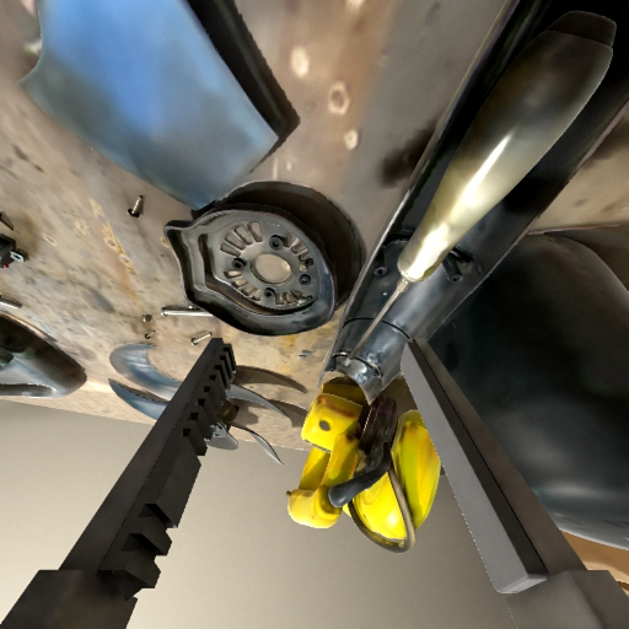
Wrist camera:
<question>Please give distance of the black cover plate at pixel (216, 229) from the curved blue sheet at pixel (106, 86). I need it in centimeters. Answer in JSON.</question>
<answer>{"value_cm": 7.2}</answer>
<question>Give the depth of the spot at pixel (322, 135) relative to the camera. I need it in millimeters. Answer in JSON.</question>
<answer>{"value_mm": 119}</answer>
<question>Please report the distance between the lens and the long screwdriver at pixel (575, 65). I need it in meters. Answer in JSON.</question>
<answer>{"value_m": 0.070}</answer>
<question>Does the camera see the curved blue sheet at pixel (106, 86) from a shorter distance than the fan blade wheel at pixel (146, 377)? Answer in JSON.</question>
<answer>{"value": true}</answer>
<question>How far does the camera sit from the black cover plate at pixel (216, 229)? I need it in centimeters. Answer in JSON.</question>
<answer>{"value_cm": 15.3}</answer>
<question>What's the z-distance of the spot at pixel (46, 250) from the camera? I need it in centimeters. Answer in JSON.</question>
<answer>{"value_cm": 19.8}</answer>
